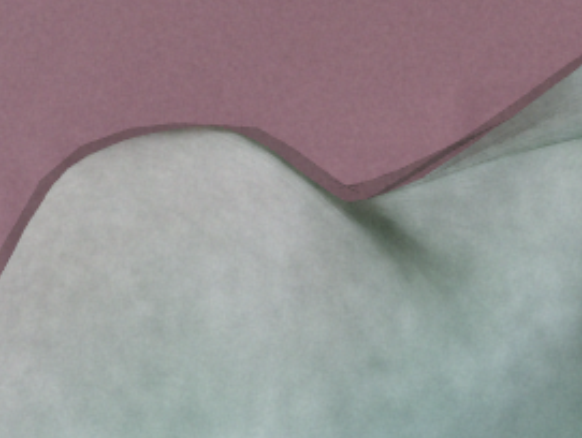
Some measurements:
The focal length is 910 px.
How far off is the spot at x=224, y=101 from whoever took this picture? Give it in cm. 13.8 centimeters
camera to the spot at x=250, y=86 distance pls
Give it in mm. 137 millimeters
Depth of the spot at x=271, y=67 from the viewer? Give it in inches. 5.3 inches
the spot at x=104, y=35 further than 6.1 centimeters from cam yep
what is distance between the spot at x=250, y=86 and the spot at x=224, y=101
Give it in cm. 0.5 centimeters
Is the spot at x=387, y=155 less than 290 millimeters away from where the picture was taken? yep
